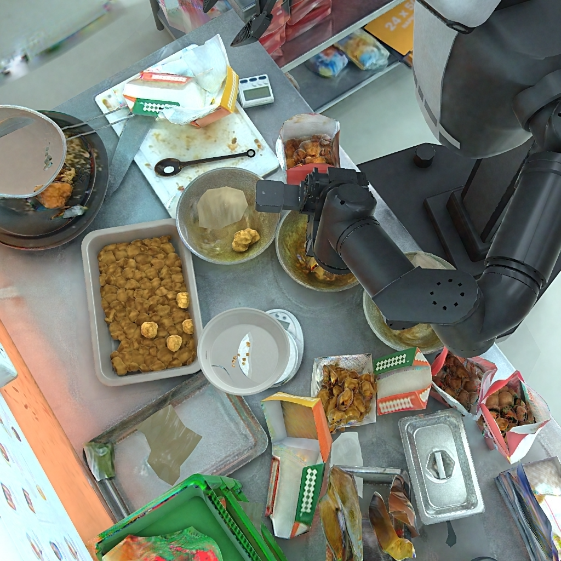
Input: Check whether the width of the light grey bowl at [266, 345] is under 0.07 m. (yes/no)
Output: no
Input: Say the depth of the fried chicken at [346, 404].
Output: 1.44 m
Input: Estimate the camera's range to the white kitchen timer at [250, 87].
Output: 1.70 m
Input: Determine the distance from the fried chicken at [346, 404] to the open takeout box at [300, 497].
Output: 0.18 m
